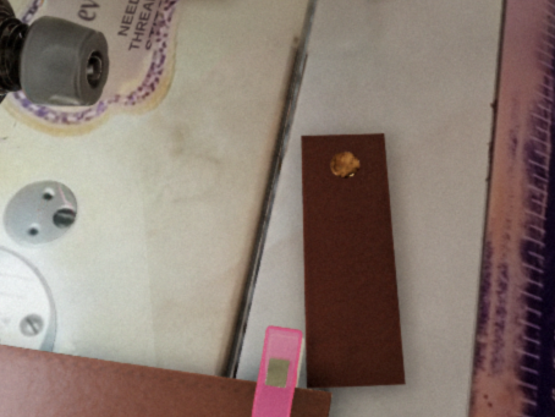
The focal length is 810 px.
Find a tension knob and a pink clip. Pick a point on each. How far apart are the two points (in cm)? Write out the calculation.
Tension knob: at (40, 77), depth: about 14.9 cm
Pink clip: at (289, 349), depth: about 23.6 cm
Offset across the image: about 8.0 cm
Depth offset = 23.6 - 14.9 = 8.7 cm
Total distance = sqrt(offset across the image^2 + depth offset^2) = sqrt(8.0^2 + 8.7^2) = 11.8 cm
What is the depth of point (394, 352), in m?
0.25
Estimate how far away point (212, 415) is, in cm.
23.6
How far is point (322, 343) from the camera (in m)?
0.25
